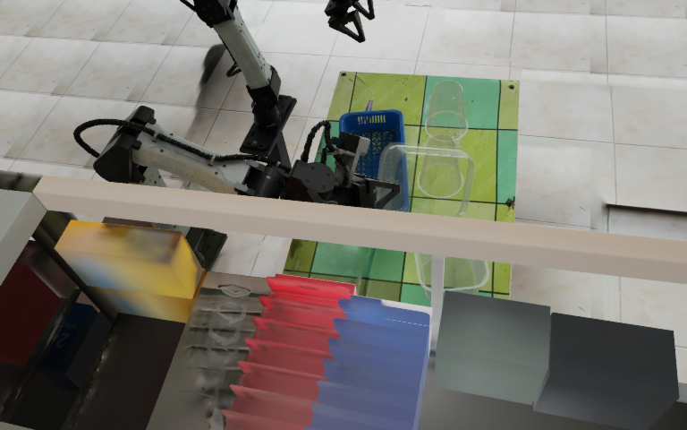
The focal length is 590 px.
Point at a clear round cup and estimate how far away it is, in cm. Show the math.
Pixel: (444, 98)
Endpoints: (429, 106), (464, 112)
Size in the image = sqrt((464 - 429)^2 + (112 - 106)^2) = 36 px
Physical size: about 8.6 cm
Depth = focal length * physical size / size in the image = 590 * 8.6 / 36 = 140.9 cm
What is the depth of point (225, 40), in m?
1.337
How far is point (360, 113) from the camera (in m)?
1.492
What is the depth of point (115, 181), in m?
1.010
